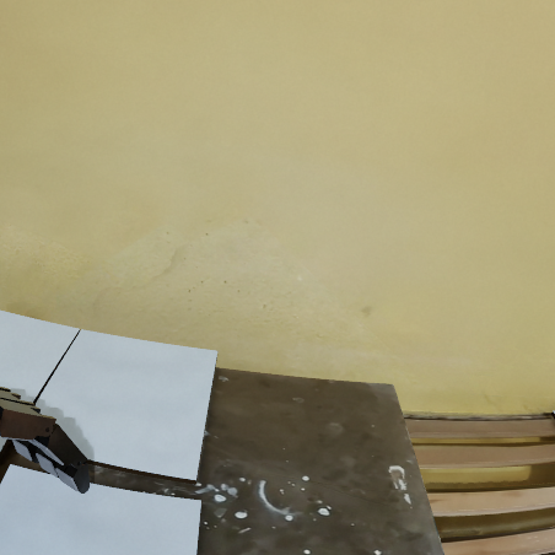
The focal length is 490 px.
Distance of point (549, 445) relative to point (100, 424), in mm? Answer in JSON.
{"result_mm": 1026}
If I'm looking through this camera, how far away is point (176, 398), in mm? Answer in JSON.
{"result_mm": 730}
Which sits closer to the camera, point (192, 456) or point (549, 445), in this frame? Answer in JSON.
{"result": "point (192, 456)"}
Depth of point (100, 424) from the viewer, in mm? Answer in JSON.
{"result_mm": 649}
